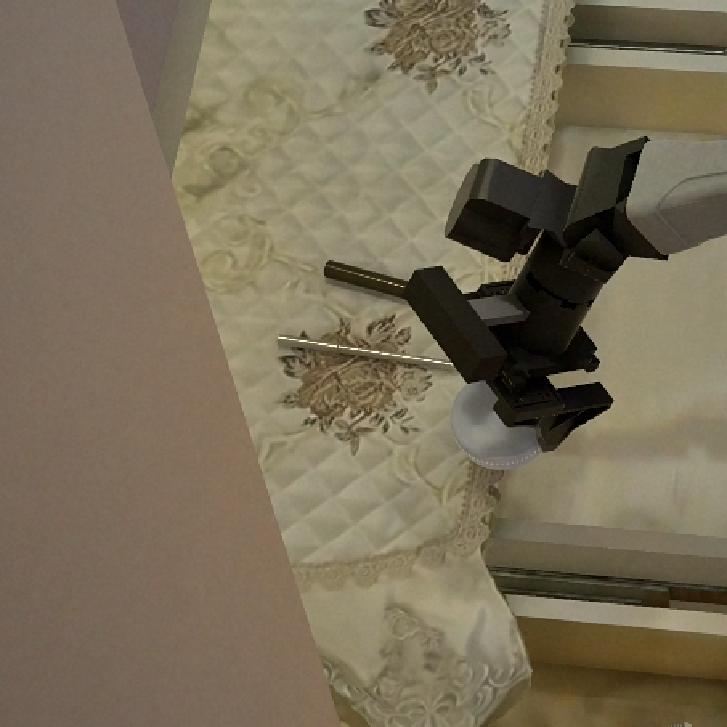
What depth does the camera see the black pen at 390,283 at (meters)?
2.47 m
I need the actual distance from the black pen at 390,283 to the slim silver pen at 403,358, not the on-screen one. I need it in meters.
0.07 m
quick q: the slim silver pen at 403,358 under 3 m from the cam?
Yes
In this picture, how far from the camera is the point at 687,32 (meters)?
2.68 m
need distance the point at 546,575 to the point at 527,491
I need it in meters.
0.11 m
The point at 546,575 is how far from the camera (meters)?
2.44 m
